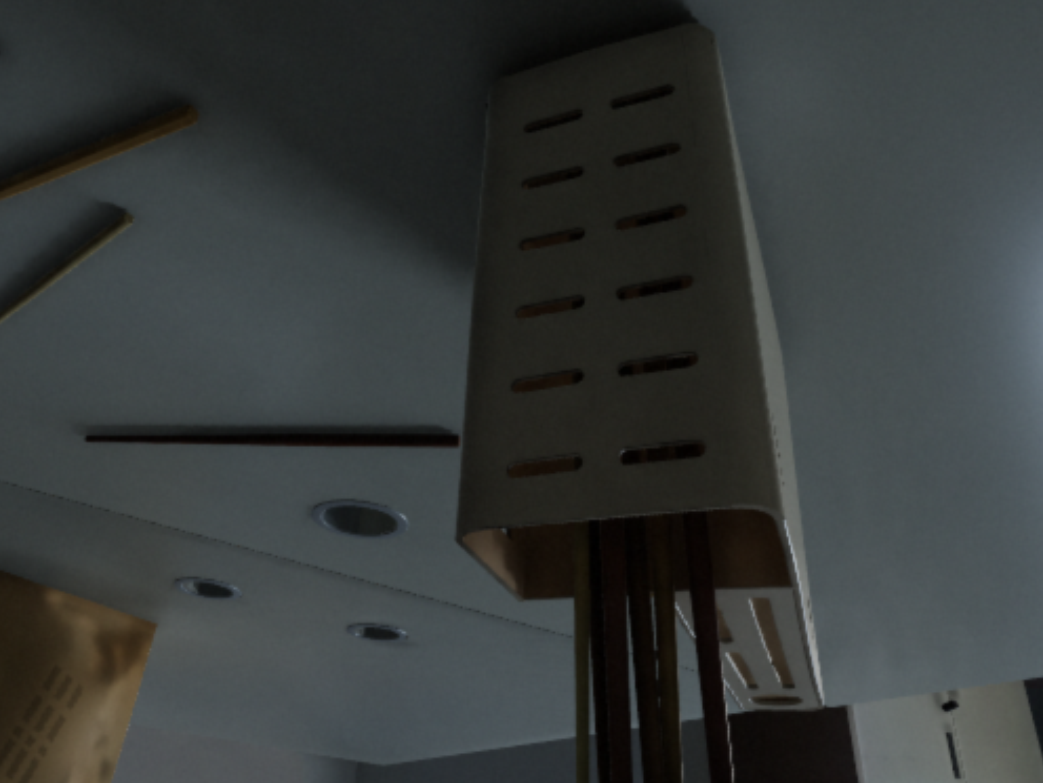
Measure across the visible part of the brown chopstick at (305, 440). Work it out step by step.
Actual size ~ 24.8 cm
Edge pixels: (86, 440), (459, 440)
Size in the image = 459 - 86 = 373 px
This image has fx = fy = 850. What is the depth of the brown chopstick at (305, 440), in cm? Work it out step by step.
Depth = focal length * actual size / size in the image = 850 * 24.8 / 373 = 56.5 cm
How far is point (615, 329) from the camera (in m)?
0.212
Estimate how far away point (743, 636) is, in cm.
26.0
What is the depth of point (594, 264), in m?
0.226
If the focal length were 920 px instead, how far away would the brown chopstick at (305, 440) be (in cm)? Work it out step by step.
Depth = focal length * actual size / size in the image = 920 * 24.8 / 373 = 61.2 cm
